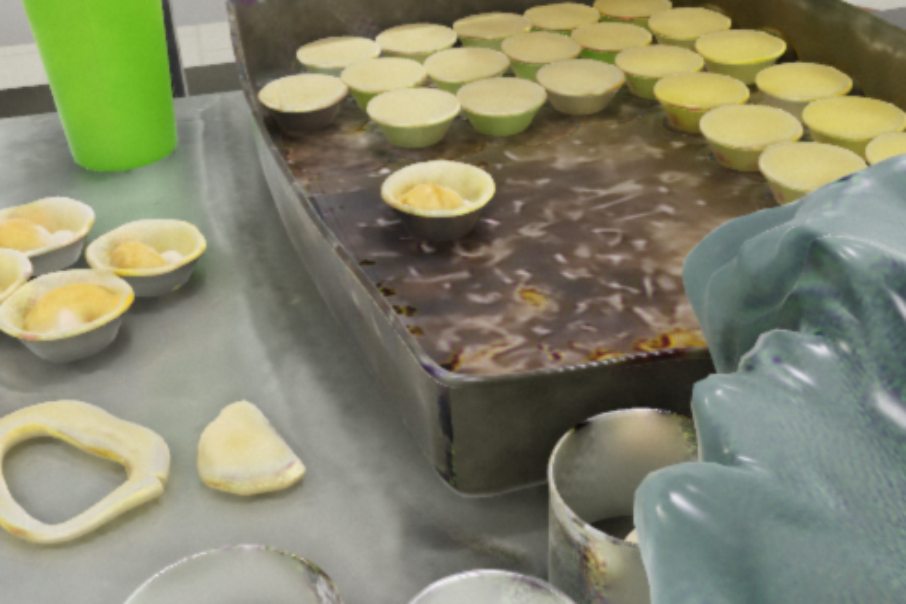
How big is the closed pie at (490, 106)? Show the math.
True size ≈ 4.5 cm
Edge pixels: (460, 106), (540, 106)
Apparent size = 540 - 460 = 80 px
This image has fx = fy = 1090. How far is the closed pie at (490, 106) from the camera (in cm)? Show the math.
Distance = focal length · true size / apparent size = 1090 · 4.5 / 80 = 61.3 cm
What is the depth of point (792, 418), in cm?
22.8
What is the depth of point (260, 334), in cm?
46.4
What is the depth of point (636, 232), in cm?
51.7
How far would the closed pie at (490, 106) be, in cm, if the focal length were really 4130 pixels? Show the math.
Distance = focal length · true size / apparent size = 4130 · 4.5 / 80 = 232.3 cm
